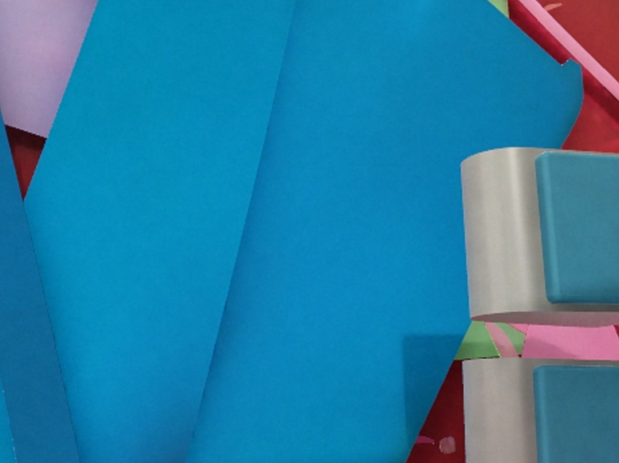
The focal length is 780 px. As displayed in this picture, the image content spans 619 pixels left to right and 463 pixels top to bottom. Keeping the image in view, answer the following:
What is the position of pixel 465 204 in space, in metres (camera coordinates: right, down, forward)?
(0.024, -0.004, 0.119)

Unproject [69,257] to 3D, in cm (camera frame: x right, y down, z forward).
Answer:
(-4.6, 0.5, 14.9)

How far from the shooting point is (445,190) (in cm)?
19.8

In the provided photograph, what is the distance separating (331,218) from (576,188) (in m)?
0.075

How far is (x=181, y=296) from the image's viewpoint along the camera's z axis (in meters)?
0.155

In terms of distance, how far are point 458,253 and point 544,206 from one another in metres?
0.082

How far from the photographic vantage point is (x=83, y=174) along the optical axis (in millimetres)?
156

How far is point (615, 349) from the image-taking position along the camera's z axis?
8.20 inches

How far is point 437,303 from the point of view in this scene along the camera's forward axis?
0.185 m

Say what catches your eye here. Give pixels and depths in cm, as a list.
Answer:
- long blue paper strip [40,419]: 13.3 cm

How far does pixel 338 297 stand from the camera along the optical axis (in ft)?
0.569

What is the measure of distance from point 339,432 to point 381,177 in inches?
2.48

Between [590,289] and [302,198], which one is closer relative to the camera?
[590,289]

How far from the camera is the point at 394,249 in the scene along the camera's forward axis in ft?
0.606

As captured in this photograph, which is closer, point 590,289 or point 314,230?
point 590,289

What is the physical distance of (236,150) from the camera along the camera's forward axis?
17.3cm

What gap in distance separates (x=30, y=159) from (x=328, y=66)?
0.076 m

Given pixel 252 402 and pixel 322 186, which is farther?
pixel 322 186
